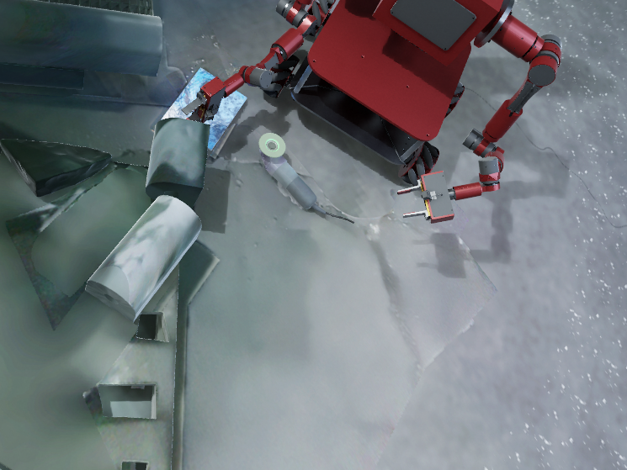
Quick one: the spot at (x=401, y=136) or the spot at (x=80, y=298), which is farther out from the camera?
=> the spot at (x=401, y=136)
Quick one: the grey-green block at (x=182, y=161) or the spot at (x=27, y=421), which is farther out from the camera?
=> the grey-green block at (x=182, y=161)
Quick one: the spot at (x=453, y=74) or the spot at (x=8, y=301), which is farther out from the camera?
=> the spot at (x=453, y=74)
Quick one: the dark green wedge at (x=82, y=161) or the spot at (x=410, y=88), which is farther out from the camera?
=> the spot at (x=410, y=88)
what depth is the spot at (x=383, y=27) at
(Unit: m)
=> 2.19 m
